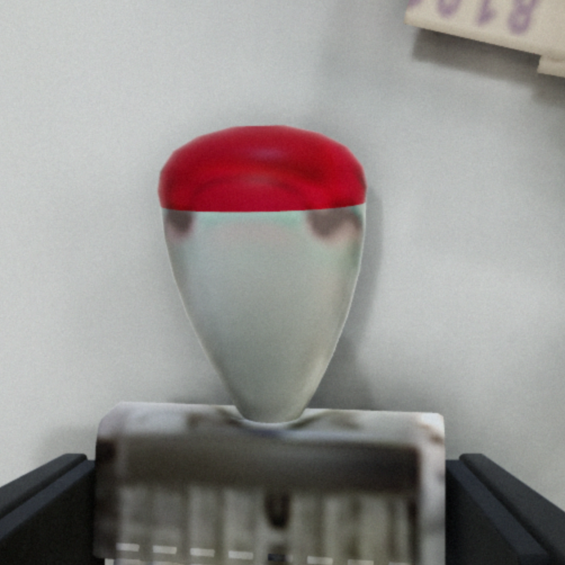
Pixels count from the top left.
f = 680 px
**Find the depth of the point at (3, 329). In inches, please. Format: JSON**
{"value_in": 5.1}

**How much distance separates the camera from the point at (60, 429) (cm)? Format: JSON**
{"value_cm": 13.3}

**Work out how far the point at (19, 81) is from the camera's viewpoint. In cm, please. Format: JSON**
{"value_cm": 11.4}

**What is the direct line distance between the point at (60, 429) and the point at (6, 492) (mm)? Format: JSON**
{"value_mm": 49}

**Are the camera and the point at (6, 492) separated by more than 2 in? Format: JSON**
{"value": true}

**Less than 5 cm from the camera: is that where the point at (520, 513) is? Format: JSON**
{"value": false}

